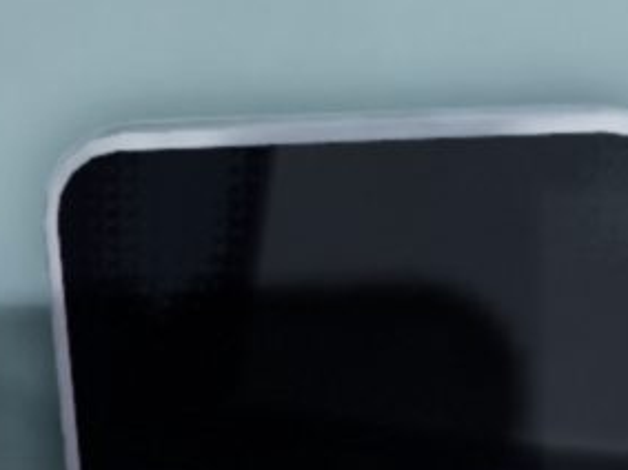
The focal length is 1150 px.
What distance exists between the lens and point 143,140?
0.460 ft

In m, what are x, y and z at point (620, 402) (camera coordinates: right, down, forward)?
(0.038, 0.021, 0.142)

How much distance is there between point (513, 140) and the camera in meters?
0.136

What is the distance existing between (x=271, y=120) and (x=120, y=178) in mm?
19

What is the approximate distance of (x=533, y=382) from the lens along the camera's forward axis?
0.142 meters

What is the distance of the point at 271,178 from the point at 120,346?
0.095 ft

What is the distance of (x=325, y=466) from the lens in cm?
14.7

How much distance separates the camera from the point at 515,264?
139 millimetres

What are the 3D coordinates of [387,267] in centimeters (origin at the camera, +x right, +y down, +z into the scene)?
(0.9, 0.4, 14.1)

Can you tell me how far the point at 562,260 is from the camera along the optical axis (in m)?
0.139

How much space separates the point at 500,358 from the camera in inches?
5.59

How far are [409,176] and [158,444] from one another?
47 mm

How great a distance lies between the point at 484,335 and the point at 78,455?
0.177ft

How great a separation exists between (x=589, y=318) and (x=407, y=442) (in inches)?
1.09

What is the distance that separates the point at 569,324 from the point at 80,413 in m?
0.062

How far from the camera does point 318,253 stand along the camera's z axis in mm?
141

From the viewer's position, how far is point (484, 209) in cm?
13.8

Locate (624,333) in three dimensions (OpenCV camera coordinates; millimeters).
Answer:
(38, 12, 140)
